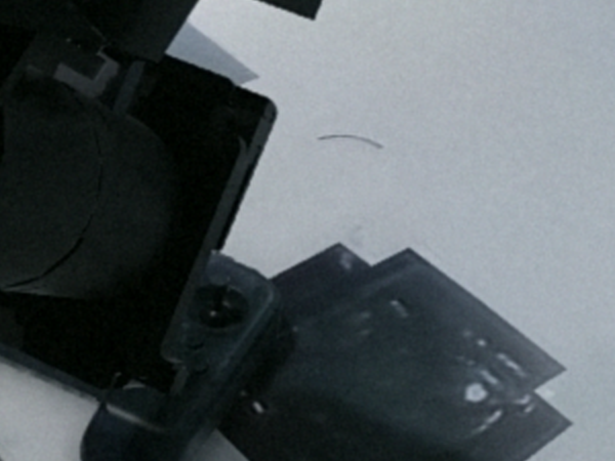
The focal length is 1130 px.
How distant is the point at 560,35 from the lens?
761 mm

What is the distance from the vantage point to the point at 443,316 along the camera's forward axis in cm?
54.1

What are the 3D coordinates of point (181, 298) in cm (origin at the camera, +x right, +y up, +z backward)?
(-3.7, -2.0, -33.0)

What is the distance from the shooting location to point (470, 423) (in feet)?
1.613

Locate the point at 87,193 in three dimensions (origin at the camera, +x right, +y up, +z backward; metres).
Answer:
(-0.053, 0.009, -0.272)

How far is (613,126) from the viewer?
68.5 cm

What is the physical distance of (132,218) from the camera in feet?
0.983

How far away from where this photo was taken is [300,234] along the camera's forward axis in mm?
575

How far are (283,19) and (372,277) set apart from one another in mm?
244

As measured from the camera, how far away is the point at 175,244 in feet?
1.087

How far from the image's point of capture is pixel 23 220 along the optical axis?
0.817 feet

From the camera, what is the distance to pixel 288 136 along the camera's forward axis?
2.093 feet

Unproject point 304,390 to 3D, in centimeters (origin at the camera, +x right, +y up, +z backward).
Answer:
(-0.1, -7.0, -49.5)
